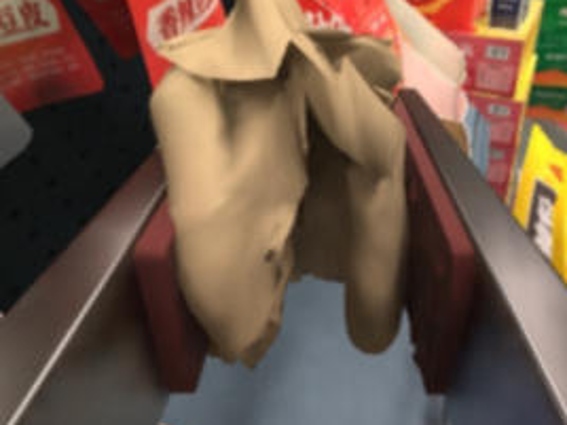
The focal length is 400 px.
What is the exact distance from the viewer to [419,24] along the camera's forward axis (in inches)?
16.65

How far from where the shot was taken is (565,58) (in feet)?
4.348

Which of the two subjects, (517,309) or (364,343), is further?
(364,343)

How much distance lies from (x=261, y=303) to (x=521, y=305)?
2.4cm

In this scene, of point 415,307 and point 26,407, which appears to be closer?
point 26,407

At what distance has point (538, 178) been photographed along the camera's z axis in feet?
0.674

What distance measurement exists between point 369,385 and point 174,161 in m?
0.299

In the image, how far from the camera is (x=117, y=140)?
0.341 meters

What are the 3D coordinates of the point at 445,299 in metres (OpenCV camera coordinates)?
(0.016, 0.008, 0.040)

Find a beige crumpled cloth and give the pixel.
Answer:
(271, 176)

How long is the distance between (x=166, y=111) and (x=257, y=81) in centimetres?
1.1

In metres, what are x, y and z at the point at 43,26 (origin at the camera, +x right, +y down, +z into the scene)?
(-0.123, -0.099, 0.208)

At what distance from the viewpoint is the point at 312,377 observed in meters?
0.320

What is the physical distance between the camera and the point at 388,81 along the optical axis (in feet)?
0.393

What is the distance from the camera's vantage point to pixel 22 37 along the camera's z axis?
20.7cm

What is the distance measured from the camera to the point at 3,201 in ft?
0.911

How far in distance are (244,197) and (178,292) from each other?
1.1cm
